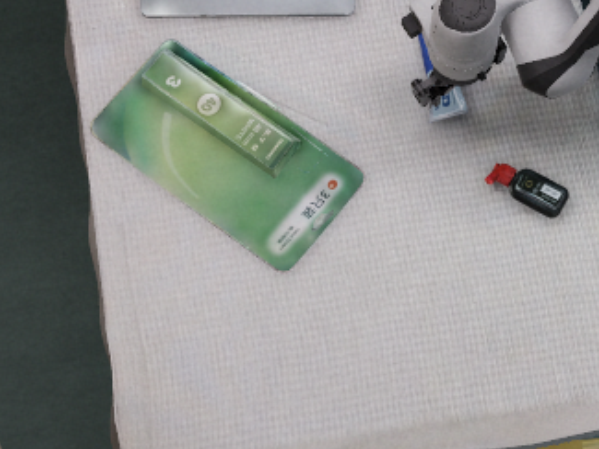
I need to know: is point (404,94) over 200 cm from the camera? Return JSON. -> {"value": true}
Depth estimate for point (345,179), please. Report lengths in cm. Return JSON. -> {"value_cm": 355}
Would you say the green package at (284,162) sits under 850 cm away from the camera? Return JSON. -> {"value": true}
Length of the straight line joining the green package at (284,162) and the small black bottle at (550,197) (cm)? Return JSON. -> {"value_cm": 37}
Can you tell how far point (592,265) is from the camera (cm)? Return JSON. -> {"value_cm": 352}
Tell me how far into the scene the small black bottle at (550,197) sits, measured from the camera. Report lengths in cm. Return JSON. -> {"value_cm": 352}
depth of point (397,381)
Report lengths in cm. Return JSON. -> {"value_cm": 346}
